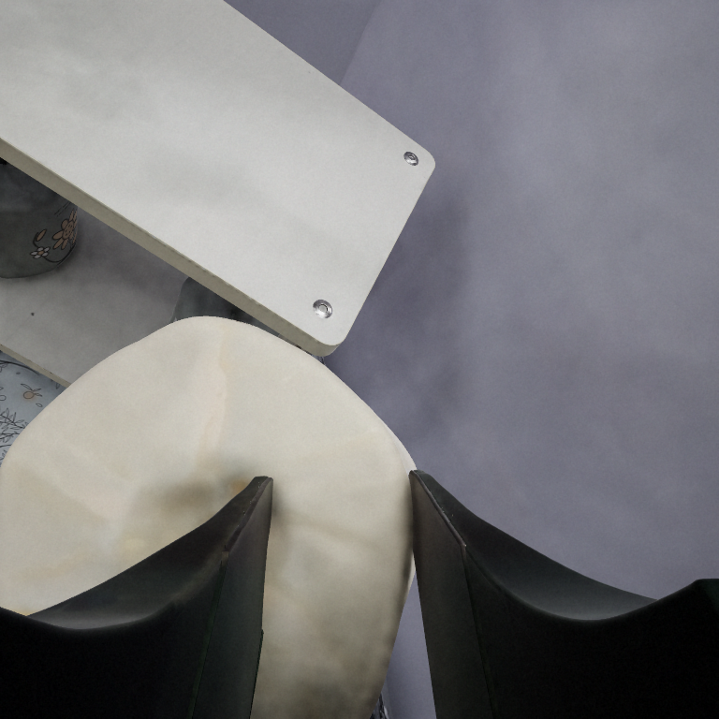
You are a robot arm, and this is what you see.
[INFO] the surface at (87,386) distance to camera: 5.7 inches.
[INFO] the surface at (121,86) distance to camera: 12.4 inches.
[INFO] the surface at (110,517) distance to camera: 5.3 inches.
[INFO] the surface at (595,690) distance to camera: 1.8 inches.
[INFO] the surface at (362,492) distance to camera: 5.3 inches.
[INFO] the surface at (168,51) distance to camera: 13.4 inches.
